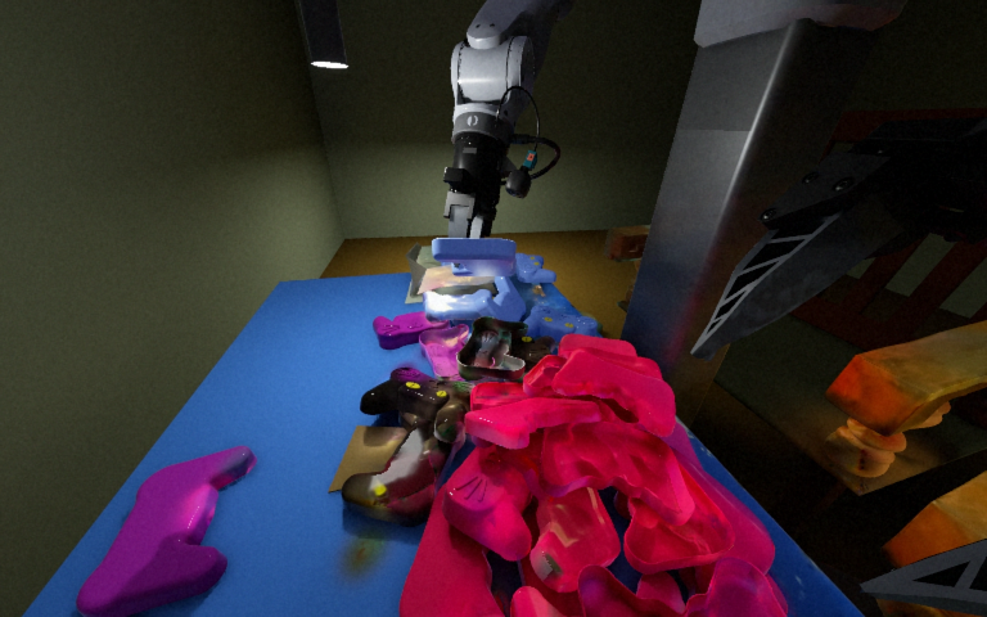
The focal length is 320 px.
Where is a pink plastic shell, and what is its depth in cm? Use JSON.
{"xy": [644, 460], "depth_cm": 28.9}
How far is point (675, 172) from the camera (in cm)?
40.5
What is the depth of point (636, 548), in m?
0.24
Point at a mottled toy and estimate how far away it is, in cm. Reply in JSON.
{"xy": [496, 337], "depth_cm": 48.4}
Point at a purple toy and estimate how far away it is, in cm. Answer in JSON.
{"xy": [151, 537], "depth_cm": 25.4}
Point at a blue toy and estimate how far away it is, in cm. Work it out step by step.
Position in the image: (503, 257)
Endpoints: (433, 257), (515, 257)
Span in the image = 515 - 433 = 82 px
Physical span ≈ 8.3 cm
Distance from the camera = focal length · physical span / span in the image = 320 · 8.3 / 82 = 32.4 cm
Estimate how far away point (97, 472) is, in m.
0.60
